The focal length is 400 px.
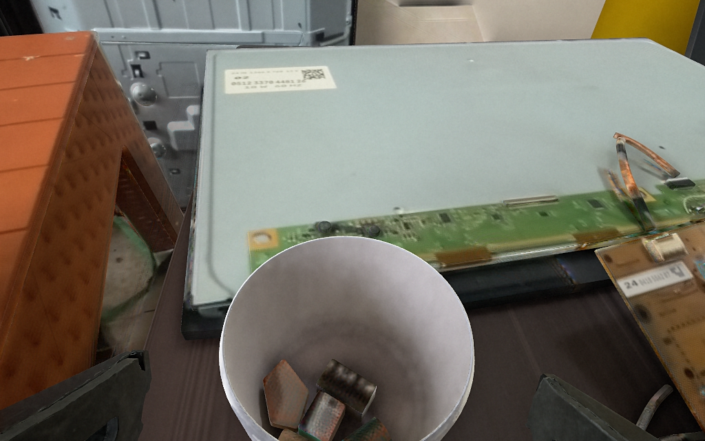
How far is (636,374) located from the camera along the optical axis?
18.2 centimetres

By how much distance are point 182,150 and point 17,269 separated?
0.486 m

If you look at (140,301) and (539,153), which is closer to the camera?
(539,153)

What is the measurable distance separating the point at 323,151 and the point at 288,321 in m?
0.133

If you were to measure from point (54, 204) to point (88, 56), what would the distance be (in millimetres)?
200

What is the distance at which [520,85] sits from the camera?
358 mm

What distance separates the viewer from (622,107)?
0.337 meters

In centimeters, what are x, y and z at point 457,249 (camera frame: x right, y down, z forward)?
(5.5, 1.5, 20.8)

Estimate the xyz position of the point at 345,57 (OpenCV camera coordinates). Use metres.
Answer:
(-0.006, -0.157, 0.386)

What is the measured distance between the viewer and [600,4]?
2.456 ft

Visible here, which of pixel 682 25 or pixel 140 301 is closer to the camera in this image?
pixel 140 301

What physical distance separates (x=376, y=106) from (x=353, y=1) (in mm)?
331

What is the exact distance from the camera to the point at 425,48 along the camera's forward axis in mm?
413

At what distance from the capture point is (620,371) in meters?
0.182

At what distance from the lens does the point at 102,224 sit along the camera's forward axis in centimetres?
32.2

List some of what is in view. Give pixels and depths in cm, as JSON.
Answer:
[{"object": "flat pentagonal block", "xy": [277, 384], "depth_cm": 15.4}, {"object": "small rectangular block", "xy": [327, 406], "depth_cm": 14.5}]

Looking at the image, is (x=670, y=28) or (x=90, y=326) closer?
(x=90, y=326)

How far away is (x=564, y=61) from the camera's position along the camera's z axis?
40.5 cm
